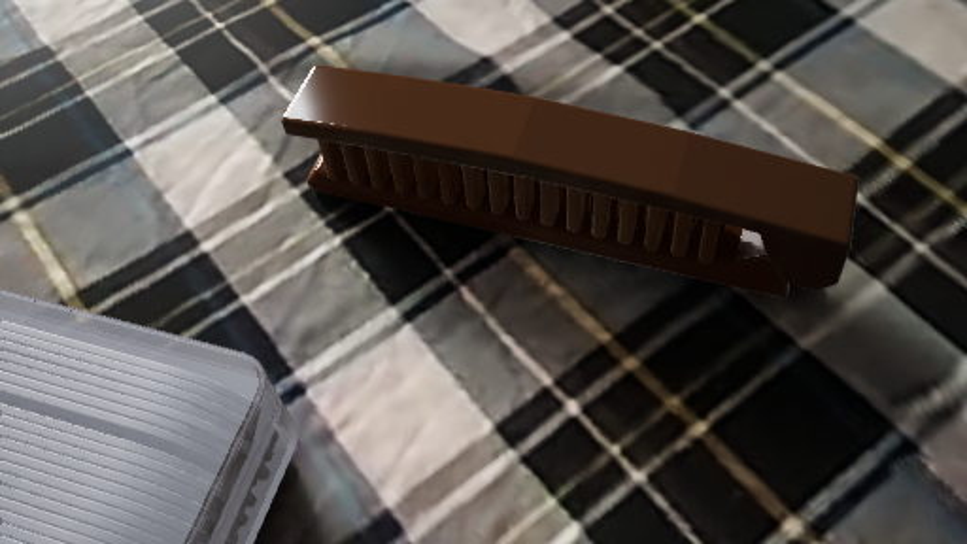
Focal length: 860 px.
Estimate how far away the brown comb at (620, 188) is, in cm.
13.8
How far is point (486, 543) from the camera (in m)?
0.129
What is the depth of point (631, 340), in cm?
14.6
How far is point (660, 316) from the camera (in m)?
0.148
